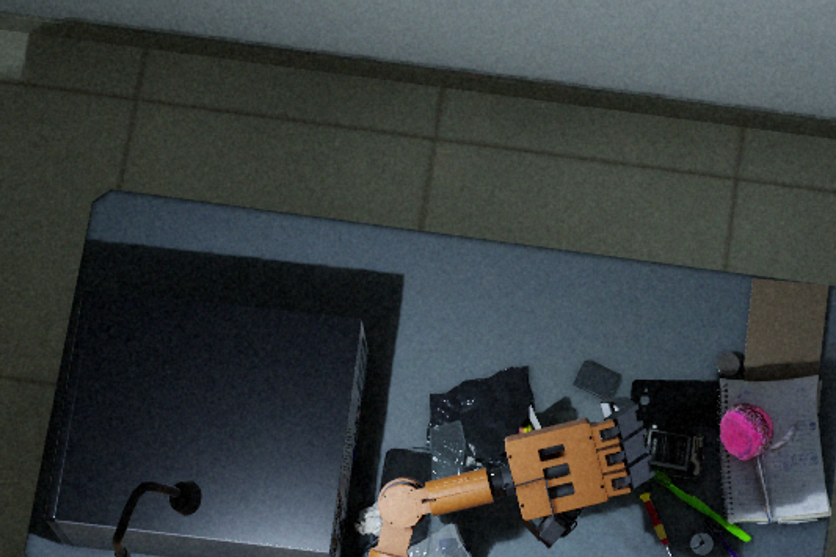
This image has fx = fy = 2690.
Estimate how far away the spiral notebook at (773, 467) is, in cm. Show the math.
Physical size ≈ 21.8 cm
Edges: (767, 381), (778, 523)
Apparent size = √((778 − 767)² + (523 − 381)²) = 142 px
Depth = focal length × physical size / apparent size = 2690 × 21.8 / 142 = 413.0 cm
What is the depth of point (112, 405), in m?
3.936
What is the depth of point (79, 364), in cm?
395.3
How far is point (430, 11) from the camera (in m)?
4.719
